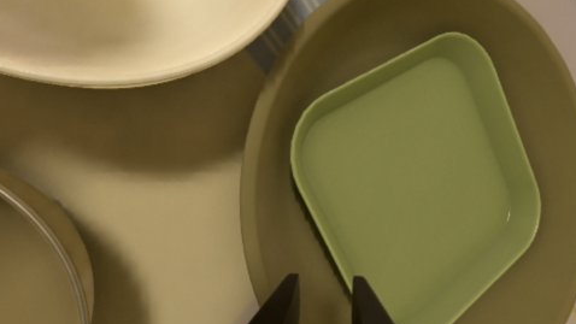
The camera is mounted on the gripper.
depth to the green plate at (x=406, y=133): 7.5 inches
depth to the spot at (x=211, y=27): 5.4 inches
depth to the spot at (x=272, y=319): 3.0 inches
